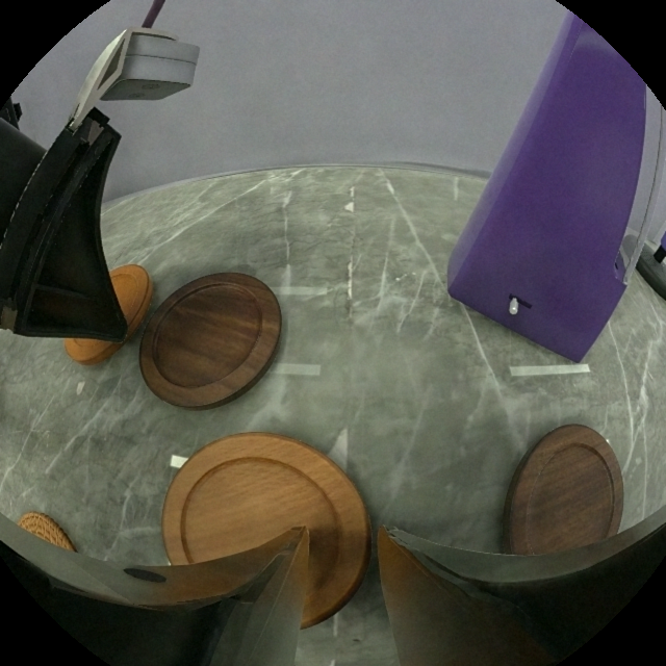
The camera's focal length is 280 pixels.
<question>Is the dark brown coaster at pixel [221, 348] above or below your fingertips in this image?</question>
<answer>above</answer>
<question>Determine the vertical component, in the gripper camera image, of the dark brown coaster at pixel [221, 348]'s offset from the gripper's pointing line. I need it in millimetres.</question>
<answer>41 millimetres up</answer>
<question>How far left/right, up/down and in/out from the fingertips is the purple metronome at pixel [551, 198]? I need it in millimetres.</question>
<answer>93 millimetres right, 118 millimetres up, 36 millimetres forward</answer>
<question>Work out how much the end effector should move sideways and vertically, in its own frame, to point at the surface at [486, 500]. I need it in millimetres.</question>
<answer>66 millimetres right, 17 millimetres down</answer>
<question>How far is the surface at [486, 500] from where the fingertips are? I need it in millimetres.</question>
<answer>70 millimetres</answer>
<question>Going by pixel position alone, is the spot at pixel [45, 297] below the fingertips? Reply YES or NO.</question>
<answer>NO</answer>
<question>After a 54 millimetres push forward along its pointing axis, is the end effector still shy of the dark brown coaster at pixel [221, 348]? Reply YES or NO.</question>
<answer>YES</answer>
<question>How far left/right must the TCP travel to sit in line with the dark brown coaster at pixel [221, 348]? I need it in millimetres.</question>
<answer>63 millimetres left</answer>
